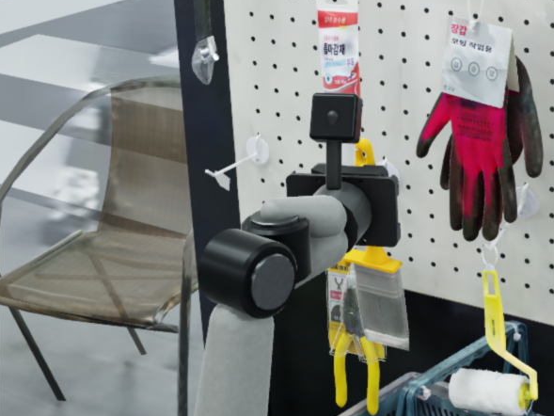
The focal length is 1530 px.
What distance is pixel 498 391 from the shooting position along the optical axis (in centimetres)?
156.9

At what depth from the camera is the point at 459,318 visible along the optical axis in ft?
5.793

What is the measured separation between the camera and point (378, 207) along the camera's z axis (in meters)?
1.369

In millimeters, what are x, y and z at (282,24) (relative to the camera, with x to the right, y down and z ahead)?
(6, -205, 1713)

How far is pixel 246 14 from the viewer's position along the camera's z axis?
1.739 m

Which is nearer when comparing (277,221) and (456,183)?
(277,221)

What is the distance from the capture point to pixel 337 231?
131.9cm

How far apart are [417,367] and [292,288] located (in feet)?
2.025

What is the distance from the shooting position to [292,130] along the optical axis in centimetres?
175.7

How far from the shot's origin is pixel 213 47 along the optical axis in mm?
1666

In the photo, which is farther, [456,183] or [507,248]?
[507,248]

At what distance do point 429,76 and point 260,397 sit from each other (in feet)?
1.646

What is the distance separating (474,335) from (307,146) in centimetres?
29.0

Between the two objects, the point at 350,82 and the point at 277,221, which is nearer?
the point at 277,221

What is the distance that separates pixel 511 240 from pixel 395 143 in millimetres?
166

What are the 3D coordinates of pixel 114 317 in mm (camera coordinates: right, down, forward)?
(-331, 223, 3110)

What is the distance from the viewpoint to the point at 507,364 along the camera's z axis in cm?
168.5

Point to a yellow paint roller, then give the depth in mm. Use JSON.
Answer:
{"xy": [492, 400], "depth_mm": 1573}
